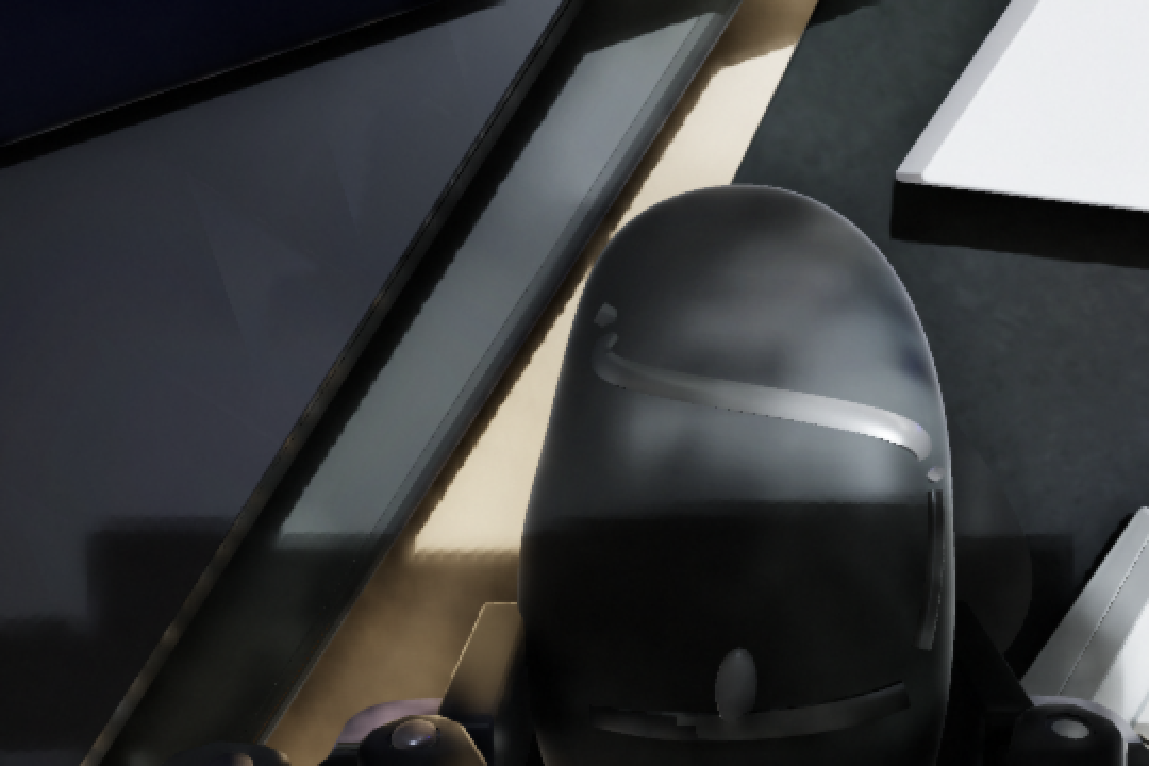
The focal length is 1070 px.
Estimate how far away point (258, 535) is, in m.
0.158
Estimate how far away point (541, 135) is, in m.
0.147
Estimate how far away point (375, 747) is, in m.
0.115
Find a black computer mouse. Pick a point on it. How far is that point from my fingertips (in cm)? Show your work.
Where the fingertips would meet: at (723, 649), depth ≈ 16.9 cm
Black computer mouse: at (713, 592), depth ≈ 13.4 cm
Ahead = object depth − fingertip depth = 13.4 − 16.9 = -3.5 cm
Right of the fingertips ≈ -0.3 cm
Down from the fingertips ≈ -1.6 cm
Total distance = √(ahead² + right² + down²) = √((-3.5)² + (-0.3)² + (-1.6)²) = 3.9 cm
